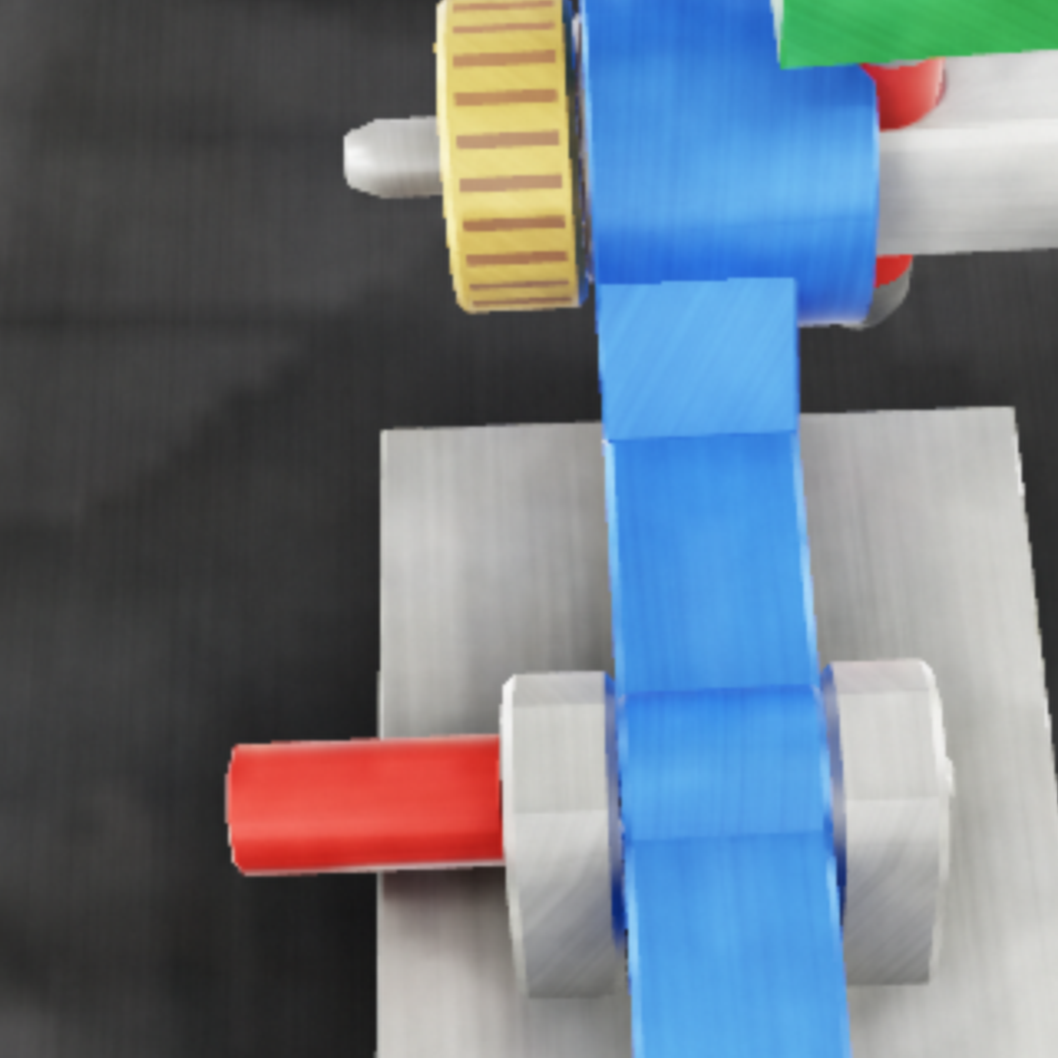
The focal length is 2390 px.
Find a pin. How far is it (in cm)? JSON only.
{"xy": [401, 808], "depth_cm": 20.8}
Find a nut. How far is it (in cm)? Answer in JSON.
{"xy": [481, 123], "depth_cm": 20.7}
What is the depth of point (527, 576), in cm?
23.4
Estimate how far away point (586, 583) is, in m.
0.234
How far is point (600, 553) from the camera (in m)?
0.235
